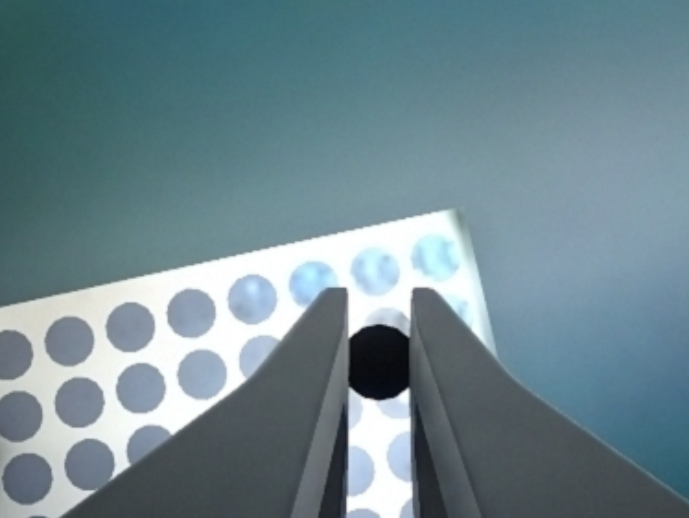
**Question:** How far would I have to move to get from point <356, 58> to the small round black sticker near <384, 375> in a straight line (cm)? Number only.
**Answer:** 9.3

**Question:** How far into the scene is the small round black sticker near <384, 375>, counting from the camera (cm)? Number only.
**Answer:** 12.4

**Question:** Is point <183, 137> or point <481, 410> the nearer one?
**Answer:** point <481, 410>

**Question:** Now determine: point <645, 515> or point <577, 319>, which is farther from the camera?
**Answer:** point <577, 319>

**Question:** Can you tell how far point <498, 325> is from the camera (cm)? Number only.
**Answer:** 19.1

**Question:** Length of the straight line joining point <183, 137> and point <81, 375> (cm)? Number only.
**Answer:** 5.2

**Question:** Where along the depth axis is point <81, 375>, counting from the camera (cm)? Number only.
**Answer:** 19.2

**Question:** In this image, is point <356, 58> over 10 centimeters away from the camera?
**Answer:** Yep

